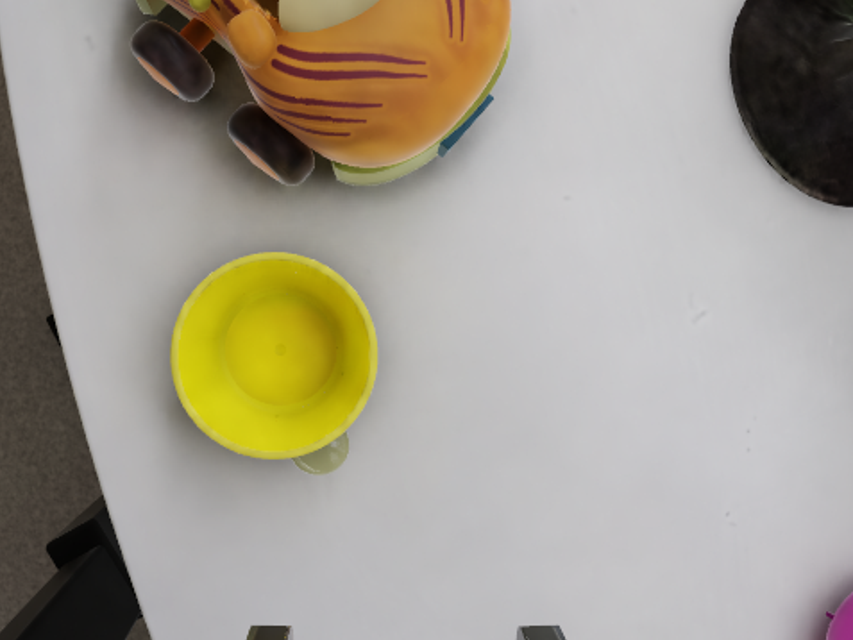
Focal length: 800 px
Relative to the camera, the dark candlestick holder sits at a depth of 23.9 centimeters.
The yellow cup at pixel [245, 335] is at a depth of 25.2 centimeters.
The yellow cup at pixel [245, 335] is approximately 5.8 centimeters in width.
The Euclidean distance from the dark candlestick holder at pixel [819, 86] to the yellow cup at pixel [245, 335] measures 21.7 centimeters.
